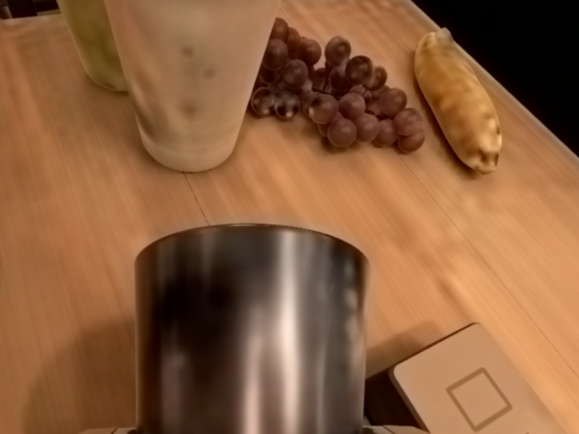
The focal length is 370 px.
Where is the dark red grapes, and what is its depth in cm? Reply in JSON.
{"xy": [291, 85], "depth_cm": 24.7}
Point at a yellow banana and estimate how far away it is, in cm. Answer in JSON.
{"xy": [473, 132], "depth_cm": 24.6}
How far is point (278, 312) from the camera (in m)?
0.08
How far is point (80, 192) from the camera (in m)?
0.21
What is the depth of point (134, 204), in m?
0.21
